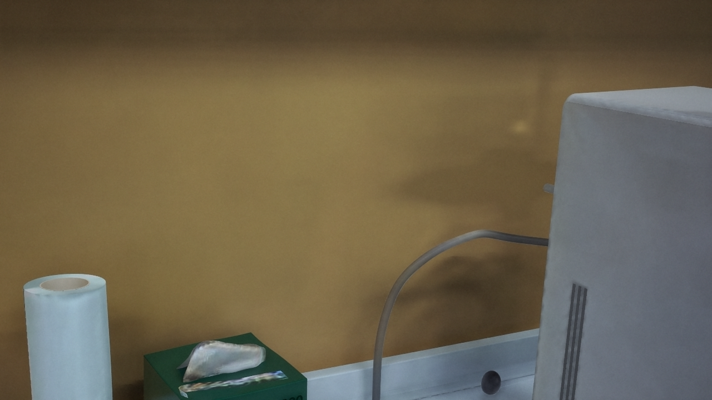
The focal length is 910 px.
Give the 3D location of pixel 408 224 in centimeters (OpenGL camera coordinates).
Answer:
(5.7, -2.7, -100.8)

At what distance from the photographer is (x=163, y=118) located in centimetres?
84.7

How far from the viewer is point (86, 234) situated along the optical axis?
33.05 inches

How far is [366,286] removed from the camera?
1.002 metres

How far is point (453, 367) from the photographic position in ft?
3.483

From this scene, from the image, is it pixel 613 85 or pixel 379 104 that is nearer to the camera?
pixel 379 104

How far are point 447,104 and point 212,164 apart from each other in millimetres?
273

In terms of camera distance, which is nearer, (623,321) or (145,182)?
(623,321)

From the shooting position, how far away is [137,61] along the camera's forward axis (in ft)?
2.700

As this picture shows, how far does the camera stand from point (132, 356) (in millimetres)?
891

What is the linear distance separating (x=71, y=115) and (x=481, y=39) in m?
0.443

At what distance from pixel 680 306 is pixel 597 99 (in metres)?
0.179

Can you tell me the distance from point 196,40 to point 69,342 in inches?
11.73

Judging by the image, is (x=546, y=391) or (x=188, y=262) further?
(x=188, y=262)

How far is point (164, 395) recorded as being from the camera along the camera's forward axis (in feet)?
2.627

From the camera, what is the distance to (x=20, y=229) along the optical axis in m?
0.810

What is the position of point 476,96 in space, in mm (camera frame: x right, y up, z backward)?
(133, 115, -1010)
